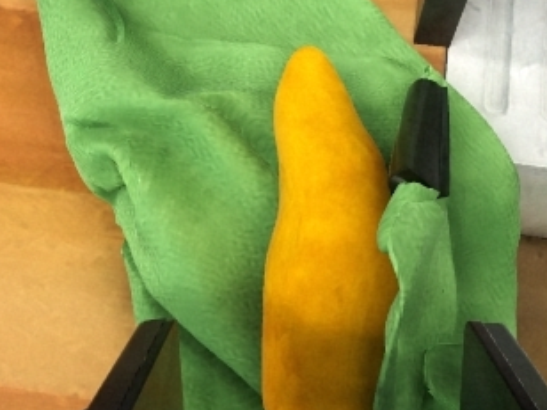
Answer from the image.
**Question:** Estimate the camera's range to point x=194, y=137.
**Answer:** Depth: 16.5 centimetres.

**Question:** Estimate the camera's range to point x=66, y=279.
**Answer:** Depth: 18.6 centimetres.

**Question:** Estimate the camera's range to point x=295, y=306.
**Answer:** Depth: 13.5 centimetres.

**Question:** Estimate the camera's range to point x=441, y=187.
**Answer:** Depth: 13.6 centimetres.

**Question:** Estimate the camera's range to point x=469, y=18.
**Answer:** Depth: 19.5 centimetres.

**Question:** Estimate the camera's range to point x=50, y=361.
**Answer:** Depth: 18.1 centimetres.

